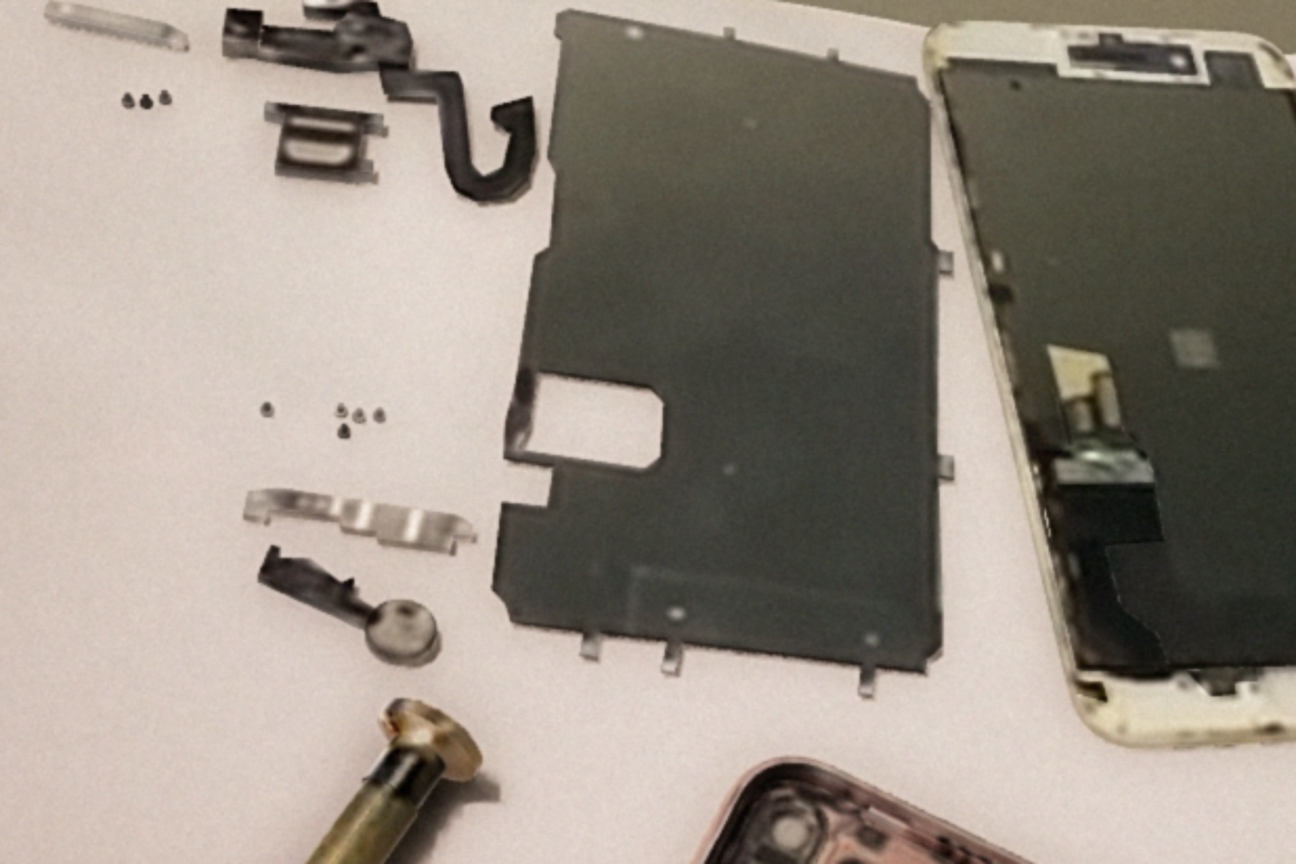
1. Tell me how wide the dark grey shield plate @ column 714, row 158 is. Use a full sentence.
Edge to edge, the dark grey shield plate @ column 714, row 158 spans 6.9 cm.
2. How far is the dark grey shield plate @ column 714, row 158 from the black display panel @ column 1217, row 567? Reply in plain English.
Straight-line distance, the dark grey shield plate @ column 714, row 158 to the black display panel @ column 1217, row 567: 11.4 cm.
